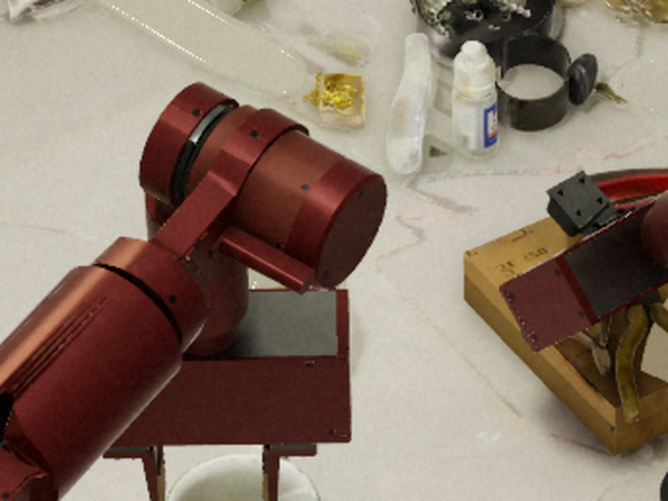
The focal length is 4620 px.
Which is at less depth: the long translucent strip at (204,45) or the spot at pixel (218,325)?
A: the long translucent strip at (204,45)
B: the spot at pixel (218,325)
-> B
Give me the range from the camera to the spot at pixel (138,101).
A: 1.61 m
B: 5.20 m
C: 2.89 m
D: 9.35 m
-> C
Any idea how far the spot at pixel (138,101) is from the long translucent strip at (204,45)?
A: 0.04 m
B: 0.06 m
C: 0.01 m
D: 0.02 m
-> B
